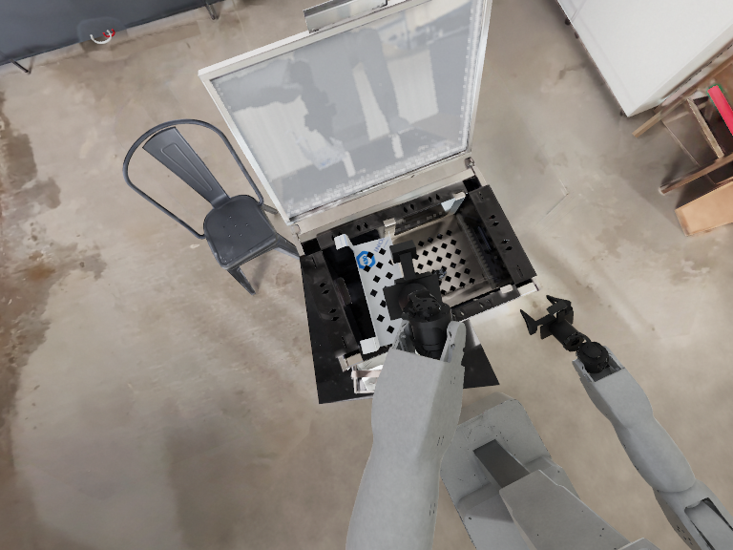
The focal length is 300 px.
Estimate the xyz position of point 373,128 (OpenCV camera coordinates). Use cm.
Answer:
(1.5, -31.4, 65.0)

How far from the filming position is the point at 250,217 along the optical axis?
149.6 centimetres

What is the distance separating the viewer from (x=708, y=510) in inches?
27.20

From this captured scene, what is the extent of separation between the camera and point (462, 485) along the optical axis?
4.568 ft

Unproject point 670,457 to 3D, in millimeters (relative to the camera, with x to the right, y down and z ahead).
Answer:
(702, 422, 699)

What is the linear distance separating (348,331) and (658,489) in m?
0.828

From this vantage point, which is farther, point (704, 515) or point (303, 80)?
point (704, 515)

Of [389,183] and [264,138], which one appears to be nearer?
[264,138]

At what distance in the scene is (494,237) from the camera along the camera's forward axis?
2.381ft

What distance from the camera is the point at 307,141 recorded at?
0.624 metres

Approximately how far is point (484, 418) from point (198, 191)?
173.2 centimetres

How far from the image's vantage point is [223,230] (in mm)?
1490

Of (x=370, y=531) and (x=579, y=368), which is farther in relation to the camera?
(x=579, y=368)

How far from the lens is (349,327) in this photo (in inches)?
27.44

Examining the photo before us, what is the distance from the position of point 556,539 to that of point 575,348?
19.03 inches

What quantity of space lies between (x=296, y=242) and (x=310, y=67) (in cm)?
36.4

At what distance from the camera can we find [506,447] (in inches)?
55.77

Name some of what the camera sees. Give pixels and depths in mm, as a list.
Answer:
- white perforated metal panel [388, 338]: 648 mm
- large perforated metal tray [431, 227]: 855 mm
- large metal box [364, 113]: 616 mm
- dark grey metal chair [251, 232]: 1482 mm
